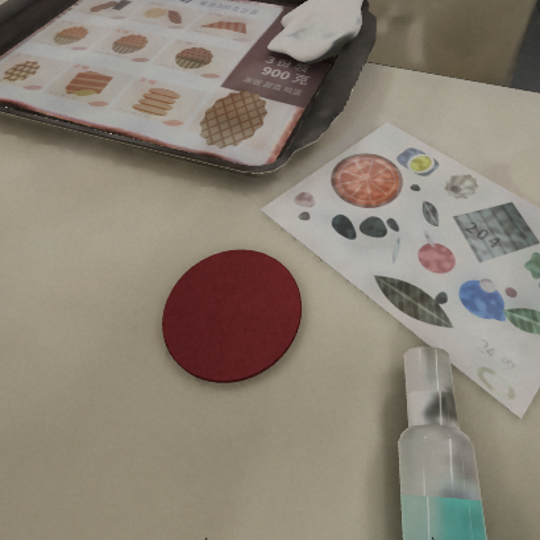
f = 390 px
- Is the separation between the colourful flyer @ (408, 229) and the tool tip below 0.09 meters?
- Nope.
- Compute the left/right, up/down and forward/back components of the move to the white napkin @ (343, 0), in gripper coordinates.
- Right 0.030 meters, then up 0.338 meters, then forward 0.274 meters.
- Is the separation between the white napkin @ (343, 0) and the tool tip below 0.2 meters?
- Nope.
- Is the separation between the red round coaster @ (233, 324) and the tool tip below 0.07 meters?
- Nope.
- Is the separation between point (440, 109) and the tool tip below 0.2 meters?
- Nope.
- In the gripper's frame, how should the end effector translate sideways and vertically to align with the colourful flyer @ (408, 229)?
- Right 0.070 meters, then up 0.102 meters.
